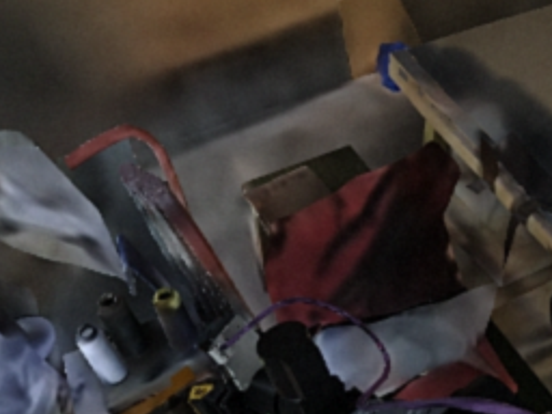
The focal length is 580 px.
**Question:** Tell me the distance from the viewpoint to the dark thread spool at 188,337. Answer in m. Round it. Return JSON.
**Answer:** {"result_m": 0.8}

**Question:** Along the viewing direction, how far away is point 192,65 in m? Round it. Return JSON.
**Answer:** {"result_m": 2.2}

**Question:** What depth would a depth sensor at the camera report for point 113,65 in m? Round it. Return JSON.
**Answer:** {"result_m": 2.1}

**Question:** Depth estimate for point 180,117, please. Answer in m. Round it. Return JSON.
**Answer:** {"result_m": 2.3}

**Question:** Where along the depth axis is point 399,227, counting from the camera in m? Round it. Return JSON.
**Answer:** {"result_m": 1.2}

**Question:** Along the viewing direction, how far away is point 123,85 in m? Round it. Return JSON.
**Answer:** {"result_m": 2.2}

**Question:** delta depth point 192,123 vs point 371,406 in m? Round it. Return JSON.
**Answer:** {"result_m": 1.9}

